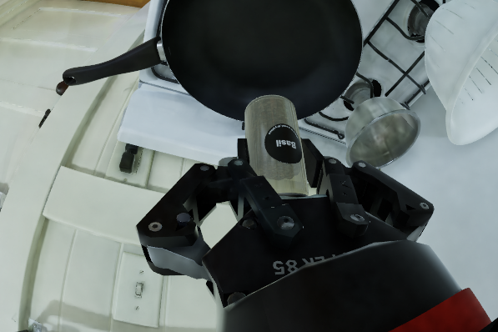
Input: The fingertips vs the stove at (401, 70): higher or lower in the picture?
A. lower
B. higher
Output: A
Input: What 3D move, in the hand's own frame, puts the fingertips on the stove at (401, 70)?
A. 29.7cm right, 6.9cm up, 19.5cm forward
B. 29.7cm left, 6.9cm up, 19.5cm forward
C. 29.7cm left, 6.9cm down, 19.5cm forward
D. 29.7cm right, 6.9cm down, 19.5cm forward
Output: A
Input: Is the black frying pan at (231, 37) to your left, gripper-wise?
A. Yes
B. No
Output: A
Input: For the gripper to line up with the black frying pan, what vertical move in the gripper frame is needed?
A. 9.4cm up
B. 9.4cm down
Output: A
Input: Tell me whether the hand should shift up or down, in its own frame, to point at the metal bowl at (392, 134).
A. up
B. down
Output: B
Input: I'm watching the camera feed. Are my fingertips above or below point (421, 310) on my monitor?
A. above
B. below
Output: A
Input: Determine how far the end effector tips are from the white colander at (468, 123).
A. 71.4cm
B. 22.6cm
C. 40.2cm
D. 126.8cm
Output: C
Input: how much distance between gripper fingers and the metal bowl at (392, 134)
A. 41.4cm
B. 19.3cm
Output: A
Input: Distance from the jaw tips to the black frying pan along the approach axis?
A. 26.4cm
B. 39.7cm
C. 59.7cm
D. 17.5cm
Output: D
